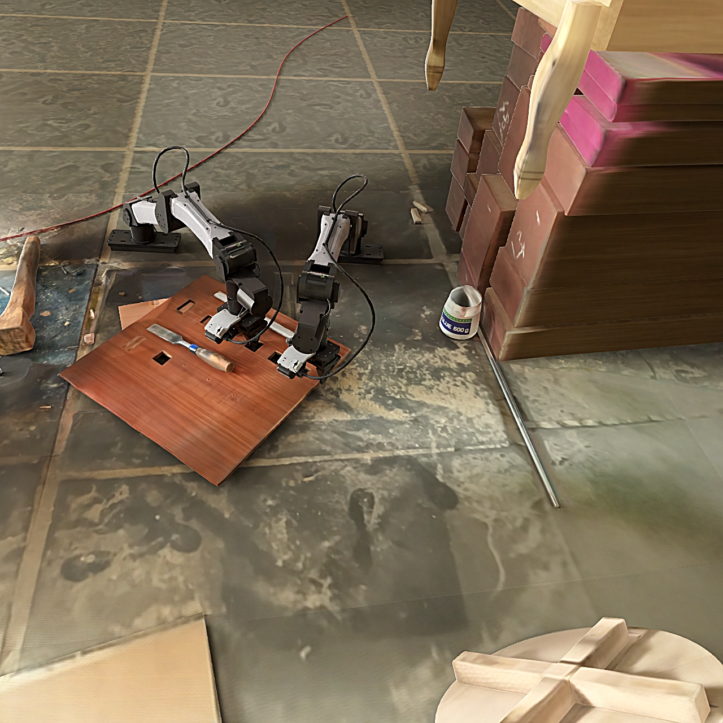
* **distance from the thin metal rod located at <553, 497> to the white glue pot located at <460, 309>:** 0.51 metres
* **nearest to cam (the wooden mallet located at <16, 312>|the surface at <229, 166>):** the wooden mallet located at <16, 312>
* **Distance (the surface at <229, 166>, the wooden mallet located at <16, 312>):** 0.95 metres
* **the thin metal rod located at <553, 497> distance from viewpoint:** 1.24 metres
